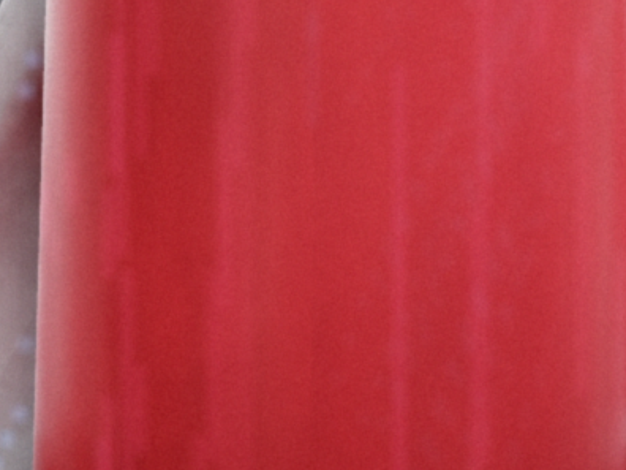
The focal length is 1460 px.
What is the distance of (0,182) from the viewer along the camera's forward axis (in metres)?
0.128

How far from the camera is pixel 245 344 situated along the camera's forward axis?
0.299 ft

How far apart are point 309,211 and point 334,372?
0.033ft

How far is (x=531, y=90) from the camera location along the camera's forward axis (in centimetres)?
9.6

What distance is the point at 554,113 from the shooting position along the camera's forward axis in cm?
9.7

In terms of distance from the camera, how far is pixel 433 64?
0.093 meters

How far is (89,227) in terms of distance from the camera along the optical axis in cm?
9.9

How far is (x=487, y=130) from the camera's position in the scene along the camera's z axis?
94mm

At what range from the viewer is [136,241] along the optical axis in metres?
0.095

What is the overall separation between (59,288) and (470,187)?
0.097ft

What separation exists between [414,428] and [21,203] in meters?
0.053

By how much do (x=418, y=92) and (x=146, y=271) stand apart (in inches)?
0.82

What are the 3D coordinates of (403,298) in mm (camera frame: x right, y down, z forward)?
(6, 4, 91)

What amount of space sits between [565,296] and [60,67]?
3.9 centimetres

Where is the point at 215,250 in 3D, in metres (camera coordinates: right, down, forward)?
(-0.006, 0.001, 0.092)

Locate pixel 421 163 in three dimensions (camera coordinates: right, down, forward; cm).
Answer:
(0.7, -0.4, 9.2)

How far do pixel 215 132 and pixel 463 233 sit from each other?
0.056 ft

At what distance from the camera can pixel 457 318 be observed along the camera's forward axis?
0.301 ft
